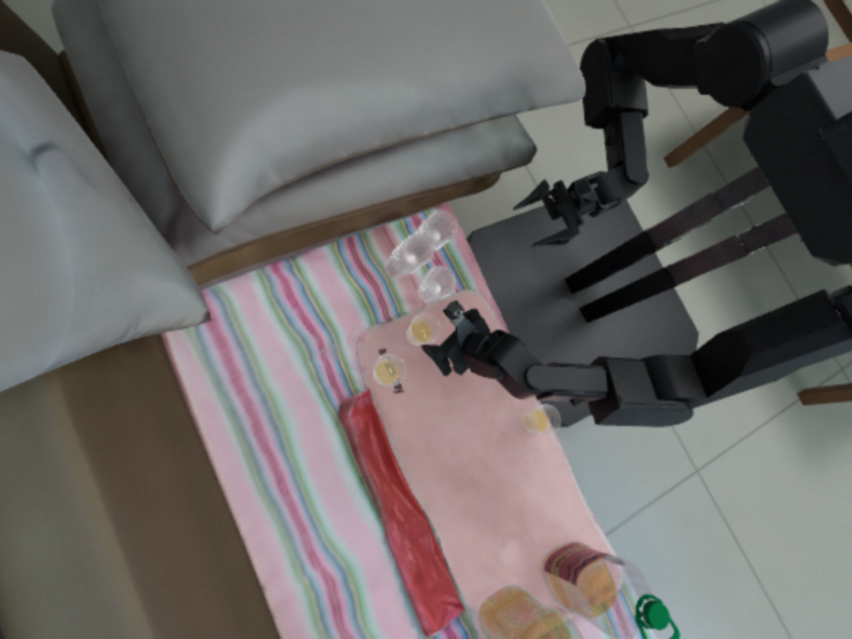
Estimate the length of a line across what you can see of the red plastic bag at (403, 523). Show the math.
Physical span ≈ 48.2 cm
Edges: (351, 396), (446, 627)
Apparent span = √((446 − 351)² + (627 − 396)²) = 250 px
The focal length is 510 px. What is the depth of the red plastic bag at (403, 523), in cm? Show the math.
Distance from the camera = focal length × physical span / apparent span = 510 × 48.2 / 250 = 98.3 cm
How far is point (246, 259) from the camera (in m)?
1.01
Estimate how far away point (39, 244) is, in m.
0.53
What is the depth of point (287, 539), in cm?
98.5
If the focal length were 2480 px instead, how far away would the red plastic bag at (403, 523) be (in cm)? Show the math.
Distance from the camera = focal length × physical span / apparent span = 2480 × 48.2 / 250 = 478.1 cm
